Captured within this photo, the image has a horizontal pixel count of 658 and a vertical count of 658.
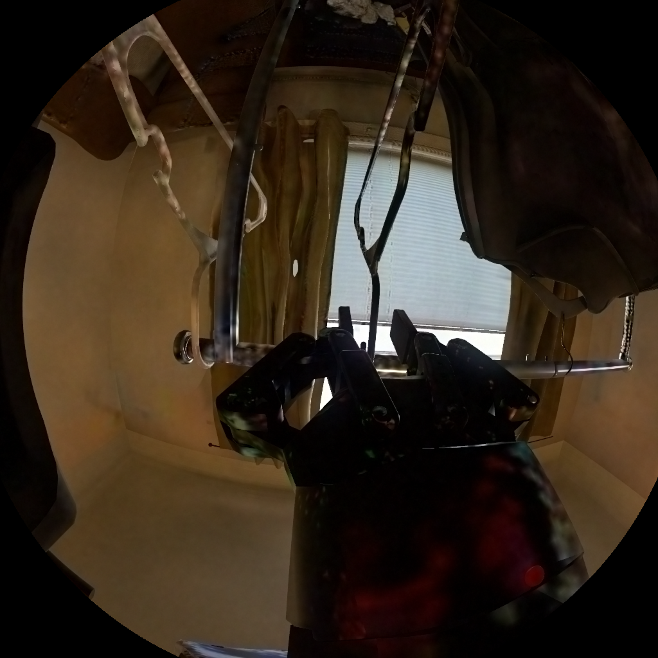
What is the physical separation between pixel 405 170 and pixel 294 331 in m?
0.908

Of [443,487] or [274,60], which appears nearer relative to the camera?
[443,487]

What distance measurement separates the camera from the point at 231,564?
2.224 ft

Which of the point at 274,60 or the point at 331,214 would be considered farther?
the point at 331,214

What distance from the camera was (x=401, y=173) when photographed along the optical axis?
118 mm

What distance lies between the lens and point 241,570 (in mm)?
656

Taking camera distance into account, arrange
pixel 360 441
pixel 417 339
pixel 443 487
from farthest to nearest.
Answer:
pixel 417 339 > pixel 360 441 > pixel 443 487

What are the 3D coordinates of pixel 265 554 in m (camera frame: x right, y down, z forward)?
(-0.291, 1.027, 0.774)

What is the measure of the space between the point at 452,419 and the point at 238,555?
1281 mm

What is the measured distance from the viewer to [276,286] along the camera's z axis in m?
0.956

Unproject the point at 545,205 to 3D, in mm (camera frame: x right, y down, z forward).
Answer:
(276, -157, 204)

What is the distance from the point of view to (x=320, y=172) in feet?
2.711

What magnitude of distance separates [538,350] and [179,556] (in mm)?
2100

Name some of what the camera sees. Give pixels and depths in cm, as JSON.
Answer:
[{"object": "white clothes hanger", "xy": [205, 243], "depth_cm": 19.6}, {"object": "metal clothes rack", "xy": [228, 241], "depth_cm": 19.5}, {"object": "dark clothes hanger", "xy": [428, 90], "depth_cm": 6.5}]

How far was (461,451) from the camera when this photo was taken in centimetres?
3.9

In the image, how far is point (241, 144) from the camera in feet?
0.596

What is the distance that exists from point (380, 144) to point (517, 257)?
0.225 metres

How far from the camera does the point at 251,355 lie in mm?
213
